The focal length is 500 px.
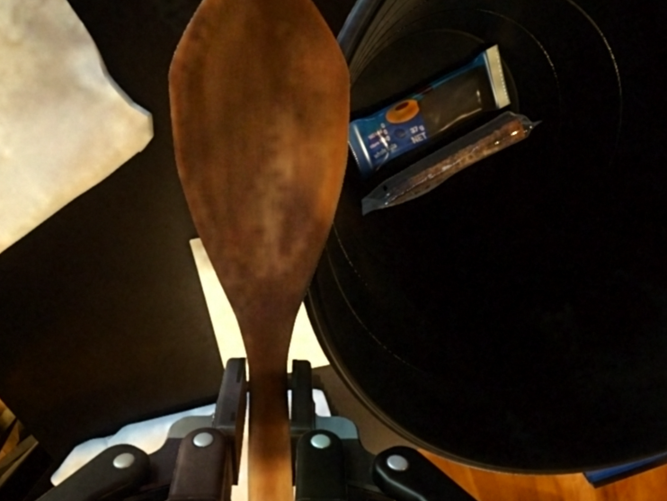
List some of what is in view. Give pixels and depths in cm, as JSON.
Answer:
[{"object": "small blue packet", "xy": [370, 145], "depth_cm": 44.0}, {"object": "brown snack bar", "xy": [467, 149], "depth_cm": 43.7}, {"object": "wooden spoon", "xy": [265, 70], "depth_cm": 13.0}]

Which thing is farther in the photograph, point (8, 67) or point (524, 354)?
point (8, 67)

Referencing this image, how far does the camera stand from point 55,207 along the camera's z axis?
0.418 m

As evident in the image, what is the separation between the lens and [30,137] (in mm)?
398

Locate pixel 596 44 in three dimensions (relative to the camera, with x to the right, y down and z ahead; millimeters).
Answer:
(171, -132, 360)

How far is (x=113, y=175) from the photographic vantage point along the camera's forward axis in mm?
435

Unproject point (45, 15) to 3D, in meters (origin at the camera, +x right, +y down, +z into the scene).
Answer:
(-0.216, -0.173, 0.376)

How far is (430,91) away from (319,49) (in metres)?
0.327

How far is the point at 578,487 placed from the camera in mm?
1738

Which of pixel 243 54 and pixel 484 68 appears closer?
pixel 243 54

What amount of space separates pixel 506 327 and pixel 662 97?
0.170m

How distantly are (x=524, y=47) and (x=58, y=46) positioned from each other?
0.357m

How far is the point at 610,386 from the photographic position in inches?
11.65

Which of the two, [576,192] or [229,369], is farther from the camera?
[576,192]

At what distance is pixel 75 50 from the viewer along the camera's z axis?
0.386 meters

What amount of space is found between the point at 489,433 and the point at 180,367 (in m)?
0.348

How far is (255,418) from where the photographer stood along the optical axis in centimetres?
16.1

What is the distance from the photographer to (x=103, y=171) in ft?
1.351
